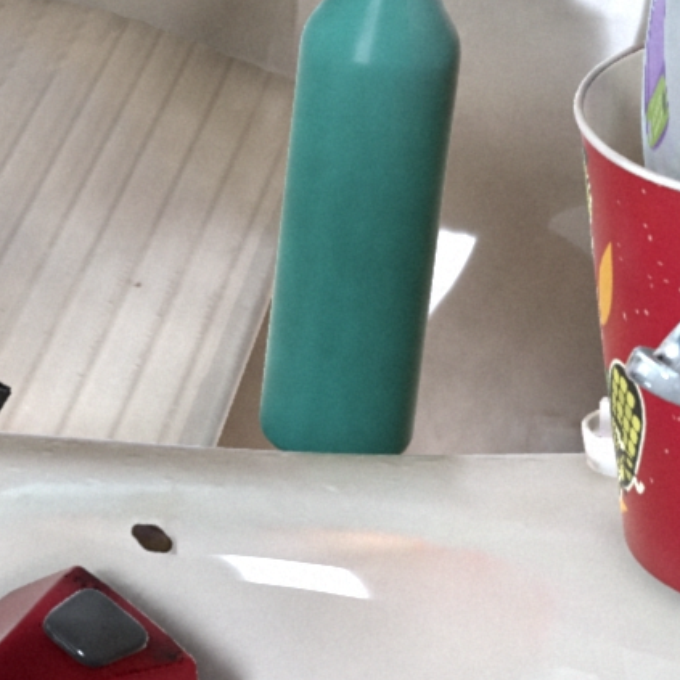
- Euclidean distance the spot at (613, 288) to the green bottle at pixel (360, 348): 0.32 meters
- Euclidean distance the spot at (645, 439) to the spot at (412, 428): 0.35 meters
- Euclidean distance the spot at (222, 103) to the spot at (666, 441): 0.68 meters
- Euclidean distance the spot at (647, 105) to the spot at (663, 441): 0.11 meters
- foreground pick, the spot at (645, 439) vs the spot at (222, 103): The spot at (645, 439)
